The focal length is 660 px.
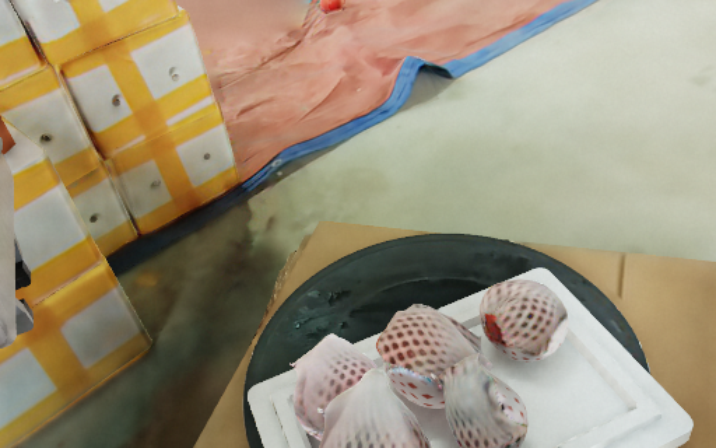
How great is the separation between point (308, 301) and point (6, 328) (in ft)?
1.277

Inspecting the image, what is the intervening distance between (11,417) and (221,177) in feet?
1.794

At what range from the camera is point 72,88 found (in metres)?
0.984

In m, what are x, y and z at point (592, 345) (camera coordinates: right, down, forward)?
(0.216, 0.111, 0.604)

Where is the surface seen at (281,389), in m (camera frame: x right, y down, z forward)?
(-0.071, 0.155, 0.612)

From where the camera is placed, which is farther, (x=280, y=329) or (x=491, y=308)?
(x=280, y=329)

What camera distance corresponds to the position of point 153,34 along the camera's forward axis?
1.017 metres

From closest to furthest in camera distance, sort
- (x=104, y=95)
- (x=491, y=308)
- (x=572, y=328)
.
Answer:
(x=491, y=308), (x=572, y=328), (x=104, y=95)

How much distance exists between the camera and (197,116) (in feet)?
3.720

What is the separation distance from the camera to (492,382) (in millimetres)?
517

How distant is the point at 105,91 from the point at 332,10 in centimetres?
94.2

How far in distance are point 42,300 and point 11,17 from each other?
1.221 feet

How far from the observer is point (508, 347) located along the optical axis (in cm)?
58.7

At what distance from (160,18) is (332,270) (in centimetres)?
51.7

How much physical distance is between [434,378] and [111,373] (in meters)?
0.593

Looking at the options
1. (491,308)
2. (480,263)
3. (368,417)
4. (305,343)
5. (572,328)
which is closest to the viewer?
(368,417)

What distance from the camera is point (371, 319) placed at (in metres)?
0.698

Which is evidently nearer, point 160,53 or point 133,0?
point 133,0

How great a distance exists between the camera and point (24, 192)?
74.8cm

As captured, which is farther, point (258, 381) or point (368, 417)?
point (258, 381)

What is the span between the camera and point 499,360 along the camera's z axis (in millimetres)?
614

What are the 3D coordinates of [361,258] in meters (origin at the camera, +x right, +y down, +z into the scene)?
(0.004, 0.040, 0.771)

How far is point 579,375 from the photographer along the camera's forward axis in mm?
590
